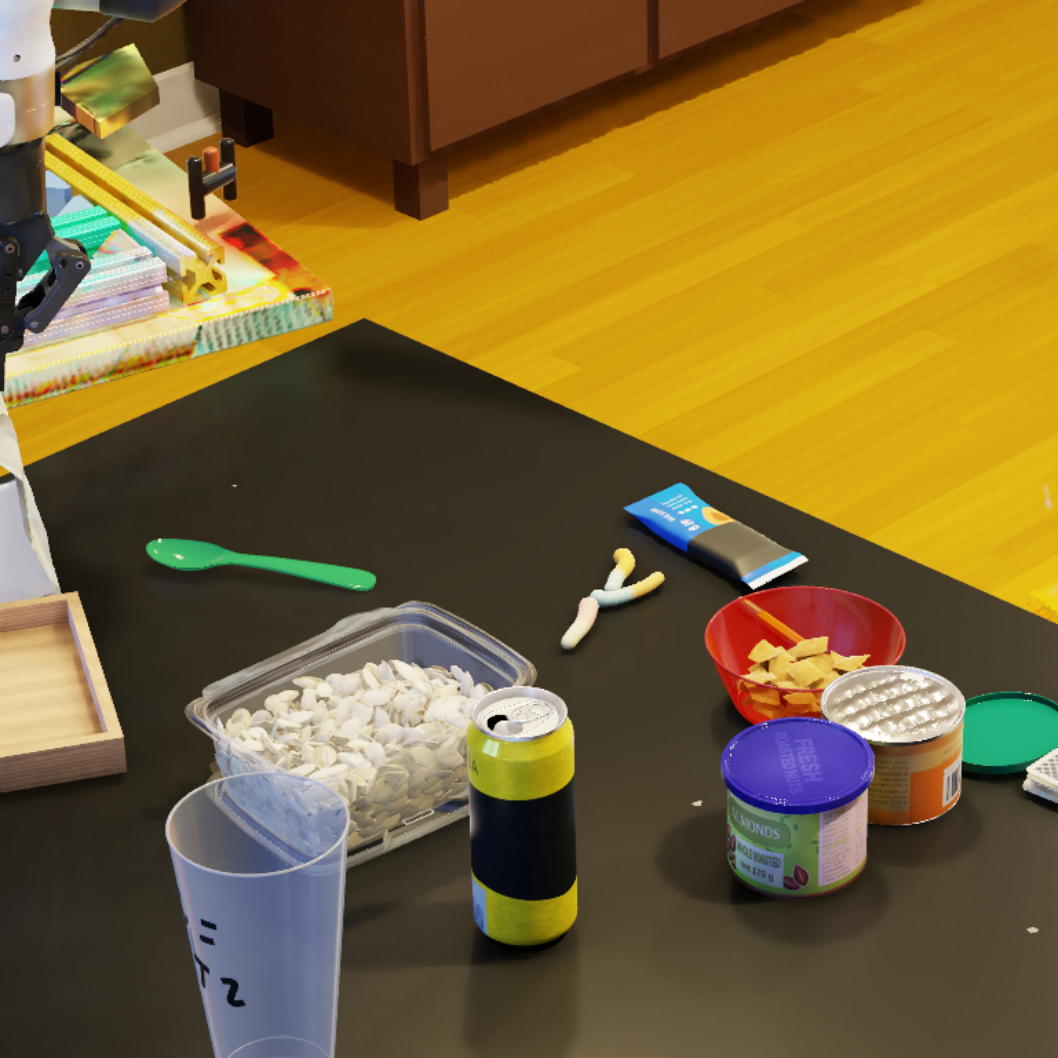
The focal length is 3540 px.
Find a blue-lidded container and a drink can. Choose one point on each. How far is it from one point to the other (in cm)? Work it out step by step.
Blue-lidded container: pixel (820, 846), depth: about 199.3 cm
Drink can: pixel (540, 836), depth: about 192.6 cm
Difference in the image plane: about 15.8 cm
Depth difference = 199.3 - 192.6 = 6.7 cm
Total distance = sqrt(difference in the image plane^2 + depth difference^2) = sqrt(15.8^2 + 6.7^2) = 17.2 cm
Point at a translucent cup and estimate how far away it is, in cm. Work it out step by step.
Pixel: (287, 931)
Edges: (183, 914), (343, 914)
Apparent size = 343 - 183 = 160 px
Actual size: about 8.0 cm
Depth = focal length * actual size / apparent size = 3540 * 8.0 / 160 = 177.0 cm
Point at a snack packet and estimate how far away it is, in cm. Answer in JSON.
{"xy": [725, 533], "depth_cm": 234.2}
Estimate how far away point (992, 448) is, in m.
4.021
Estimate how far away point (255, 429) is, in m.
2.521
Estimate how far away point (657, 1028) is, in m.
1.908
